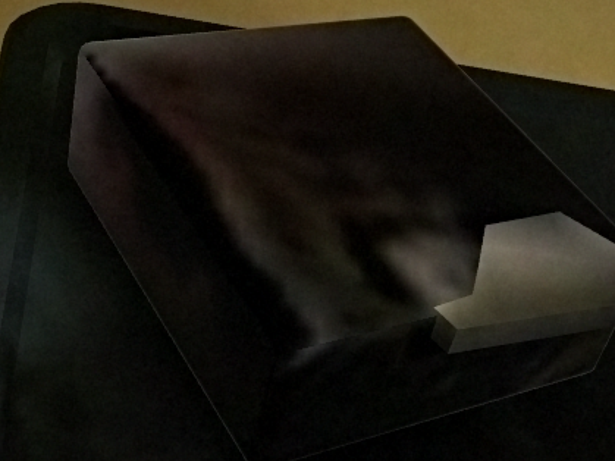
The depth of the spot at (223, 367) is 30.7 cm.
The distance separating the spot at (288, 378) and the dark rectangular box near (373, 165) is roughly 7.9 cm.
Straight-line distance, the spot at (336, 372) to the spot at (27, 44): 19.6 cm.
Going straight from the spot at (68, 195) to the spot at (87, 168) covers 2.3 cm.
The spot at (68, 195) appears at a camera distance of 38.4 cm.
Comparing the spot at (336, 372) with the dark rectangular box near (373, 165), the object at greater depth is the dark rectangular box near (373, 165).
